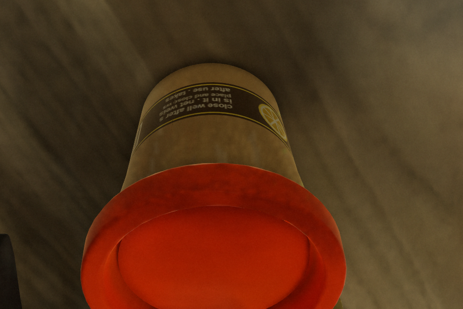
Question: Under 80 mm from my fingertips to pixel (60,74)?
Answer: yep

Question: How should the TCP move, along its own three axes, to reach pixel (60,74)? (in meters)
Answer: The gripper should go 0.045 m to the left, 0.024 m up and 0.038 m forward.

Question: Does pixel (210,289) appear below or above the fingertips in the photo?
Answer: Pixel (210,289) appears below the fingertips in the photo.

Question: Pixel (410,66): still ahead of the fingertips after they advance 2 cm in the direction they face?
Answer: yep

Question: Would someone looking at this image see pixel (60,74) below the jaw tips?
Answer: Nope.

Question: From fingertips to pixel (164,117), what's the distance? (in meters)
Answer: Around 0.031 m, I'd say.

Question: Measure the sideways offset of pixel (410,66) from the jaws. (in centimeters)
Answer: For pixel (410,66): 4.5 cm to the right.

